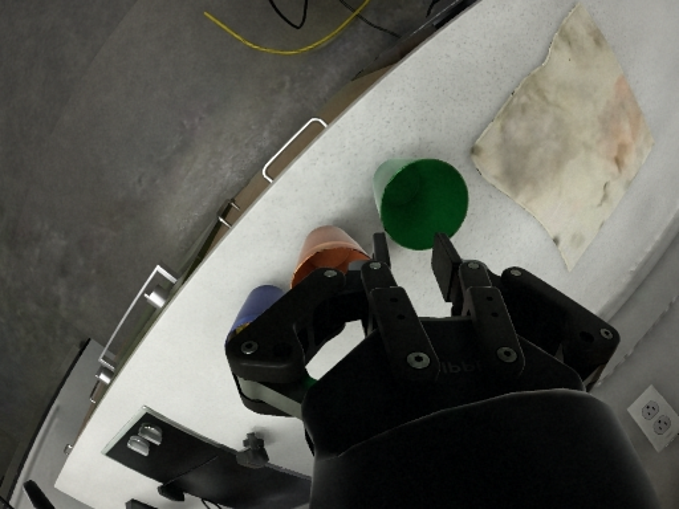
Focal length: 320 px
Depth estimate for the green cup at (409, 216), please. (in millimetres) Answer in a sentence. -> The green cup at (409, 216) sits about 310 millimetres away.
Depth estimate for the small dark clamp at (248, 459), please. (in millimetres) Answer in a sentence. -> The small dark clamp at (248, 459) sits about 419 millimetres away.
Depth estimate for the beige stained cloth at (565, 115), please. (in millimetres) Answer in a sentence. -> The beige stained cloth at (565, 115) sits about 303 millimetres away.
